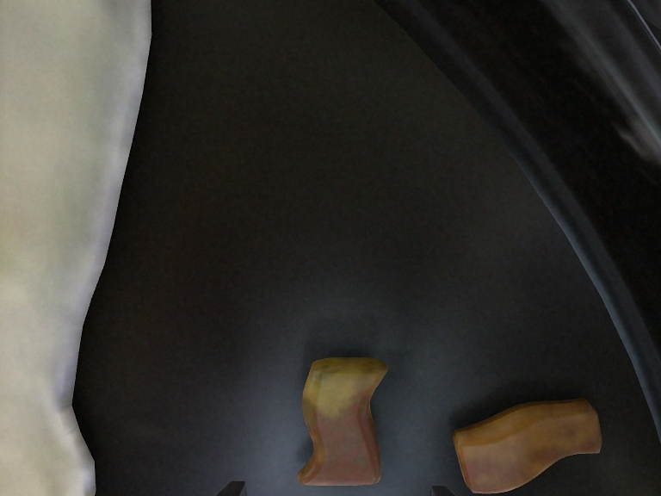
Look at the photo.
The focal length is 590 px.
Of point (392, 274) and point (605, 130), the camera is farther from point (392, 274).
As far as I can tell, the cooked meat slice at (349, 413) is 12.3 cm from the camera.
Point (77, 343) and the cooked meat slice at (349, 413) sit about 5.6 cm from each other.
